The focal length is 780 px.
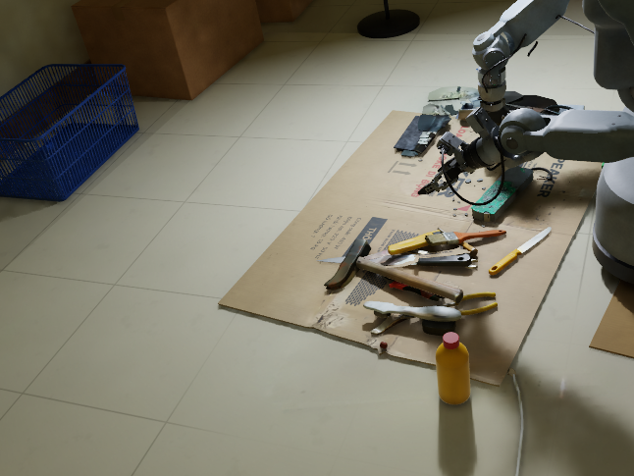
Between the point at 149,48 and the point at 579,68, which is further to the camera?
the point at 149,48

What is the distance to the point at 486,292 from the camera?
178.6cm

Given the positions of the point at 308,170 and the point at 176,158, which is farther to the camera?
the point at 176,158

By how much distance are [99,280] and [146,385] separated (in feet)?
1.528

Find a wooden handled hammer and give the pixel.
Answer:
[343,275]

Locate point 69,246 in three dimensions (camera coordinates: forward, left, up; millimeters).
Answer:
(2283, 719, -26)

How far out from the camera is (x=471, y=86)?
2.664 meters

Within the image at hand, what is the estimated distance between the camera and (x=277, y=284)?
6.444ft

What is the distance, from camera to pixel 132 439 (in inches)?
64.68

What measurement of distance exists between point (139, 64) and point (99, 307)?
126.2cm

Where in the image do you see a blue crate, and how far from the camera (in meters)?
[64, 183], 2.595 meters

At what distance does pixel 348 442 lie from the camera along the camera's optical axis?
5.044ft

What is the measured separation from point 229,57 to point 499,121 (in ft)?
4.369

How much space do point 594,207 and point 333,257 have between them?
0.687m

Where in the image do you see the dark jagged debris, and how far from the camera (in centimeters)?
[423, 129], 243.3 centimeters

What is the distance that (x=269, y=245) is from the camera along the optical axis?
6.944ft

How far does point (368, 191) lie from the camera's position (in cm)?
223.2

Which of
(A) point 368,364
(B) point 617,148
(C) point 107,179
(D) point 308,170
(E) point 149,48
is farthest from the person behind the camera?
(E) point 149,48

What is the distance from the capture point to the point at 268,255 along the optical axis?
2068 millimetres

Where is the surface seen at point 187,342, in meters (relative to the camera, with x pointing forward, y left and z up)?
(1.859, 0.306, -0.246)
